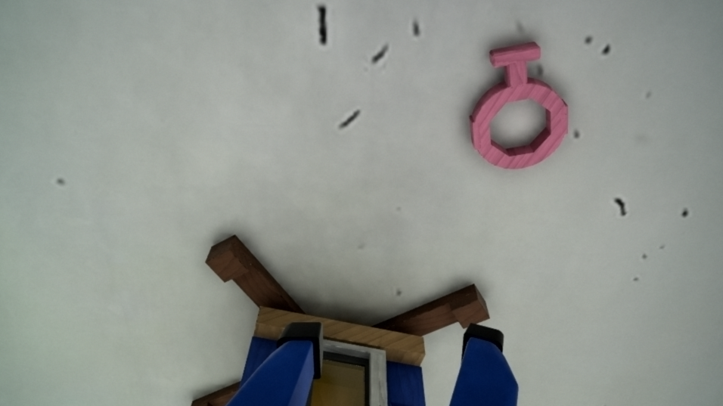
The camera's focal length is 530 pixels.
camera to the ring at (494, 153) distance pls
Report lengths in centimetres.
20.7 centimetres

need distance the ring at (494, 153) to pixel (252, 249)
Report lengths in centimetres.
11.7 centimetres

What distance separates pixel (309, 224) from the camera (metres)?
0.236 metres

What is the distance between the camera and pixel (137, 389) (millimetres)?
299 millimetres

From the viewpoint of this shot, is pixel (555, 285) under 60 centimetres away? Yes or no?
Yes

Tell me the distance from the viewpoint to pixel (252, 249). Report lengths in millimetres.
244 millimetres

